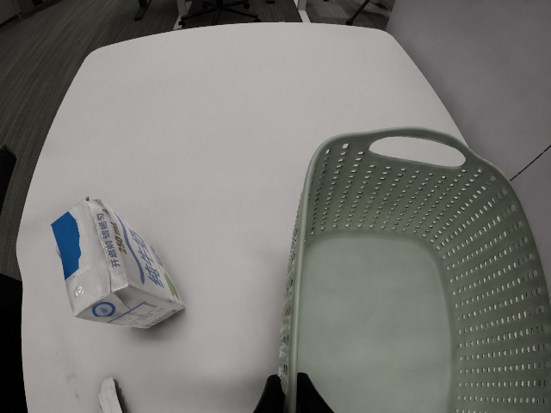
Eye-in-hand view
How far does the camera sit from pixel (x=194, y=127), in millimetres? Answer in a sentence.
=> It's 297 mm away.
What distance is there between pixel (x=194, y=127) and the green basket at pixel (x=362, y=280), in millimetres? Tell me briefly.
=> Roughly 239 mm.
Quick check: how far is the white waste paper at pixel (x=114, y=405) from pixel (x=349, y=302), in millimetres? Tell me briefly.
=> 205 mm
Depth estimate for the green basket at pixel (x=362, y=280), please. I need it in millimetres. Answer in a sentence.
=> I'd estimate 187 mm.
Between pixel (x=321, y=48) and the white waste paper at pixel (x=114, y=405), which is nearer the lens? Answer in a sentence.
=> That's the white waste paper at pixel (x=114, y=405).
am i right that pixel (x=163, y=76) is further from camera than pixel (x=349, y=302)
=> yes
